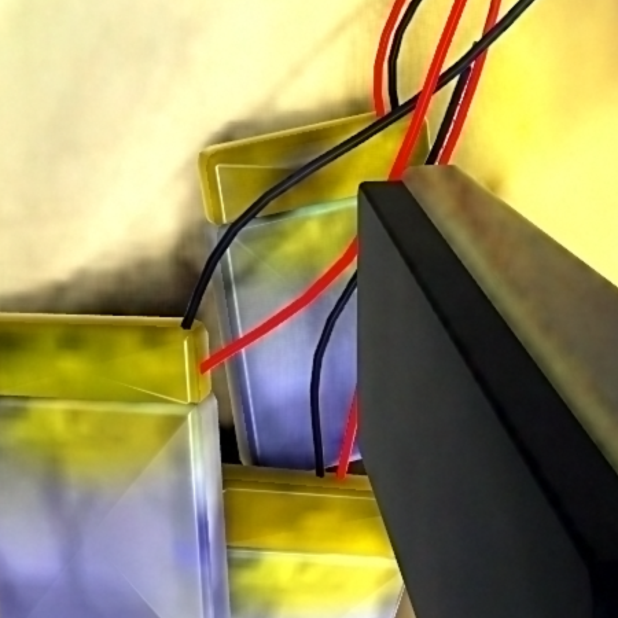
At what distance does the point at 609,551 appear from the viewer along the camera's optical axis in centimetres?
5.3

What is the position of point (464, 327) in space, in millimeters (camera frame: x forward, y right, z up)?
(77, 8, -1)

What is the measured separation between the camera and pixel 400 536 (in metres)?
0.095

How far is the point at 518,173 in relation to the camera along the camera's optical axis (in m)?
0.140

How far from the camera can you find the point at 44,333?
120mm

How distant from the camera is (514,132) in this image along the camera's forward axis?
0.139 meters

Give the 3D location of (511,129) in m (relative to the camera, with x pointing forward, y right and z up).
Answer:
(0.139, 0.018, 0.016)

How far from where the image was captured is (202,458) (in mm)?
119

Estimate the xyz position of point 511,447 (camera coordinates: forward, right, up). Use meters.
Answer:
(0.063, 0.008, -0.006)

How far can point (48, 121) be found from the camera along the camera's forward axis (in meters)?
0.125

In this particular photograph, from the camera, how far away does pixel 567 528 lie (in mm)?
55

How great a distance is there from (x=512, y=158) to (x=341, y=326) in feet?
0.074

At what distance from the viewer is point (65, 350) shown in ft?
0.394
